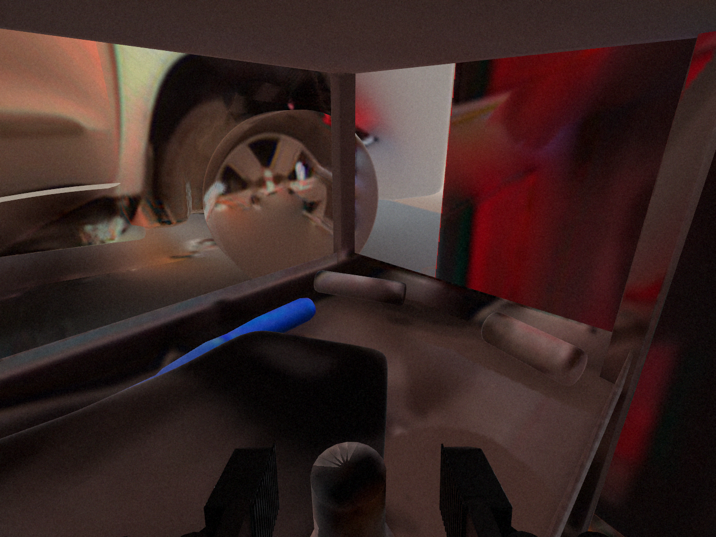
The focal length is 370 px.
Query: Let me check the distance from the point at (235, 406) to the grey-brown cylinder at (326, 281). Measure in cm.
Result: 34.5 cm.
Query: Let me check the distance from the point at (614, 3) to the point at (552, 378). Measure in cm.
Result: 30.6 cm.
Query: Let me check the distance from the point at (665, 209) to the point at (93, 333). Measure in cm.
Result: 53.3 cm.
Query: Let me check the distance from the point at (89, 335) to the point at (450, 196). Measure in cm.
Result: 50.5 cm.
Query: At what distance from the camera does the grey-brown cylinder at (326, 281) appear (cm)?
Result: 53.9 cm.
